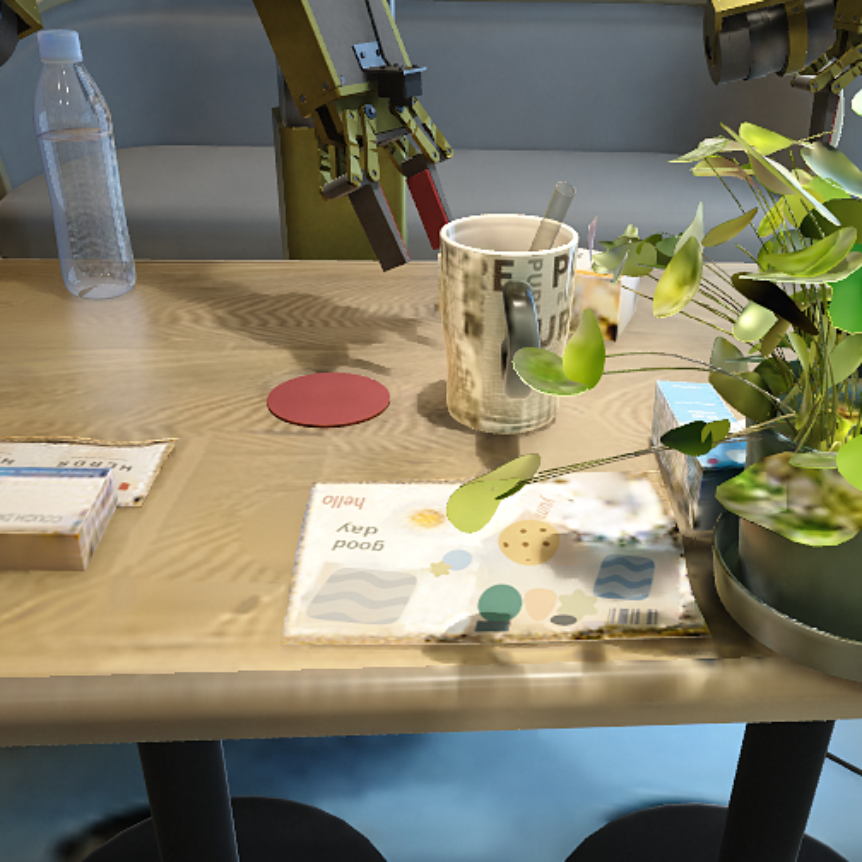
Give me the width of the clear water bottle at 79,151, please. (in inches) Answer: 2.3 inches
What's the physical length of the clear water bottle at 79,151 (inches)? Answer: 7.5 inches
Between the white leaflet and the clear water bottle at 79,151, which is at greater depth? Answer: The clear water bottle
